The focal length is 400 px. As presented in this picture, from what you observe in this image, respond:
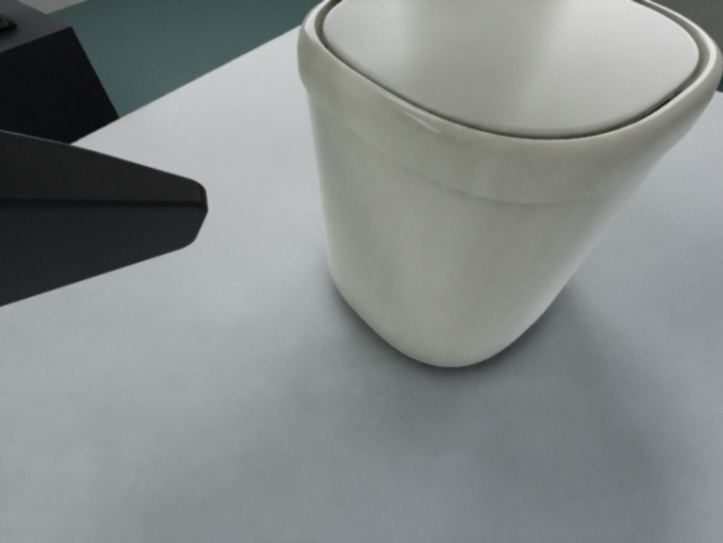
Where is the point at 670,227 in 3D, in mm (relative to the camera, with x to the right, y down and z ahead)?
(204, -29, 266)

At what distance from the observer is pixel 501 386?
0.201 meters

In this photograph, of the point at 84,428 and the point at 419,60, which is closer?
the point at 419,60

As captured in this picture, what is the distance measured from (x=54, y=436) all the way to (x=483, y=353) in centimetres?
20.4

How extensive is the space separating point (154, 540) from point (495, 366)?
16.9 centimetres

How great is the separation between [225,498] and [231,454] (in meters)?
0.017

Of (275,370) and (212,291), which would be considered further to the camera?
(212,291)

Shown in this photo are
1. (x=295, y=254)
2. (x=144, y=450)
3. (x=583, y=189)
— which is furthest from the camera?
(x=295, y=254)

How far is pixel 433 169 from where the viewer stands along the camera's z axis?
0.111 m

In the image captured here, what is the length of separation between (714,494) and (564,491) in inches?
2.51

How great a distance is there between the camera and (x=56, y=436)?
0.185 m

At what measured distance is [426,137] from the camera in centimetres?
10.7

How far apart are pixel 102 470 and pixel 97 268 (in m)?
0.172

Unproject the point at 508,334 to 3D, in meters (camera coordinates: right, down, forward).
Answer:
(0.069, 0.029, 0.188)

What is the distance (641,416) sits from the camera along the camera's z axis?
0.192 m

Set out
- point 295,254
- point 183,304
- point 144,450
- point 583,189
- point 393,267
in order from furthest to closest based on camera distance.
point 295,254
point 183,304
point 144,450
point 393,267
point 583,189

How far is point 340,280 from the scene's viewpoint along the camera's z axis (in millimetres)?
218

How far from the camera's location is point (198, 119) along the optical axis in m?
0.338

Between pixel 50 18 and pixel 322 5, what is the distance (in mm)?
497

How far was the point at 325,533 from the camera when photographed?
164 mm

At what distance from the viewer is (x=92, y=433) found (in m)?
0.186

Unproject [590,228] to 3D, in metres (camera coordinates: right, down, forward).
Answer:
(0.077, -0.014, 0.135)
